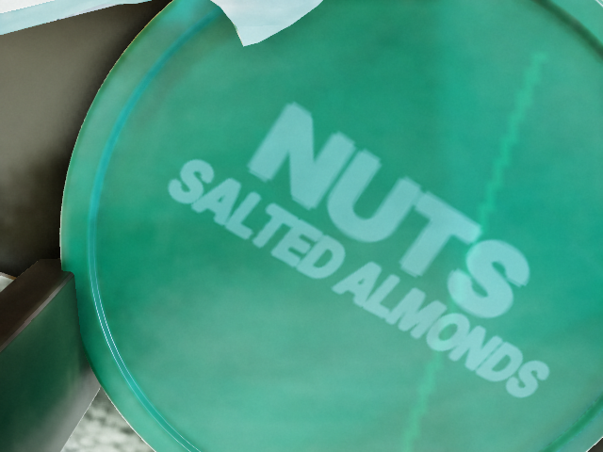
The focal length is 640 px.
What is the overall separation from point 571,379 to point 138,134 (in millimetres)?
70

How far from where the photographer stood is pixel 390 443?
96 mm

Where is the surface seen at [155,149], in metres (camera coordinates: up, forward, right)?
(0.010, 0.084, -0.019)

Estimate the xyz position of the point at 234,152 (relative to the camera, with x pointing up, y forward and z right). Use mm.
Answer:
(10, 84, -9)

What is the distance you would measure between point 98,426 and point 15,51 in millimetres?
58

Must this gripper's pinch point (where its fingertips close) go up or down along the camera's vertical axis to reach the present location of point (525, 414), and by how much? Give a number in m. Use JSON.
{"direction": "down", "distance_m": 0.018}

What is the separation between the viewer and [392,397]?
0.309 ft

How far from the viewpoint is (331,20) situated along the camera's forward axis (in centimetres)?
8.0

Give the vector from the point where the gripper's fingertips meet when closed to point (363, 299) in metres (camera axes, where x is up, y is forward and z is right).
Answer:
(0.000, -0.020, -0.002)

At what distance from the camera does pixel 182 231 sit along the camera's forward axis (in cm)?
8.7

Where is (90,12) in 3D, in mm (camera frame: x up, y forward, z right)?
(29, 87, -29)

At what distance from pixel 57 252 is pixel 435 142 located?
58mm

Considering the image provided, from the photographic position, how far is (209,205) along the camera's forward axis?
86mm

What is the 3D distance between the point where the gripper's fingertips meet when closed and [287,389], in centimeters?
2.5

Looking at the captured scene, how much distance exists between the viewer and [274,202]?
0.086 metres

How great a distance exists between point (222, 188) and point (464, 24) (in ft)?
0.123

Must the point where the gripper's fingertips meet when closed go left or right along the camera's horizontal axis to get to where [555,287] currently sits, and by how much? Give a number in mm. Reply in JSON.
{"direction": "right", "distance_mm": 24}

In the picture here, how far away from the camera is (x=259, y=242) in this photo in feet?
0.288

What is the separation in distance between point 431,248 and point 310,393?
0.091ft

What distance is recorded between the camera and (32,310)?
75 millimetres

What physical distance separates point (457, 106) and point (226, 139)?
0.099 ft

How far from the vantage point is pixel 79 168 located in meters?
0.084
